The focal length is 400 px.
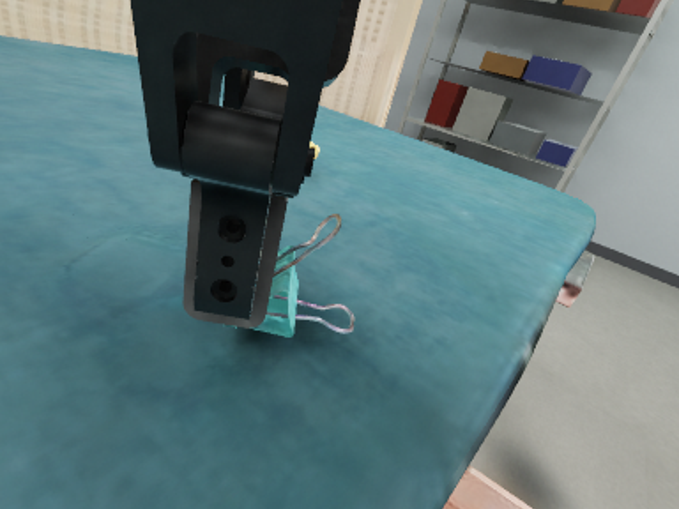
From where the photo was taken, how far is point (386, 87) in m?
0.689

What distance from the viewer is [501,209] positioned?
37.2cm

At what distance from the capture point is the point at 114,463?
7.7cm

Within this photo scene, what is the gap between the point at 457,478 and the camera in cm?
10.4

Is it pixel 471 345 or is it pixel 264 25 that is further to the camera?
pixel 471 345

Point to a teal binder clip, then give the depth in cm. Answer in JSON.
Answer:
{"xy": [283, 322], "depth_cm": 12.2}

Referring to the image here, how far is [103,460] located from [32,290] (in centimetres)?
6.7

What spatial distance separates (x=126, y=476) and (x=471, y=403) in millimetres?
98

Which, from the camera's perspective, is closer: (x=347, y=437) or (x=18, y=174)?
(x=347, y=437)

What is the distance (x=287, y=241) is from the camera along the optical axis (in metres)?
0.196

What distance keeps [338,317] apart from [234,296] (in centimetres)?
6.0

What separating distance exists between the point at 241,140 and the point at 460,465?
3.86 inches

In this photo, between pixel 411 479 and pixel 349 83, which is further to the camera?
pixel 349 83

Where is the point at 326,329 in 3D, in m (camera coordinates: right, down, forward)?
(-0.005, 0.027, 0.140)

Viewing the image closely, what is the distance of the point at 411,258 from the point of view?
0.217 meters

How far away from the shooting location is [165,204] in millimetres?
196

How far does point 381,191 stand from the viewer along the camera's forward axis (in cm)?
32.1

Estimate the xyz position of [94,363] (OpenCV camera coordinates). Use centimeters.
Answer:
(-6.4, 2.9, 9.8)
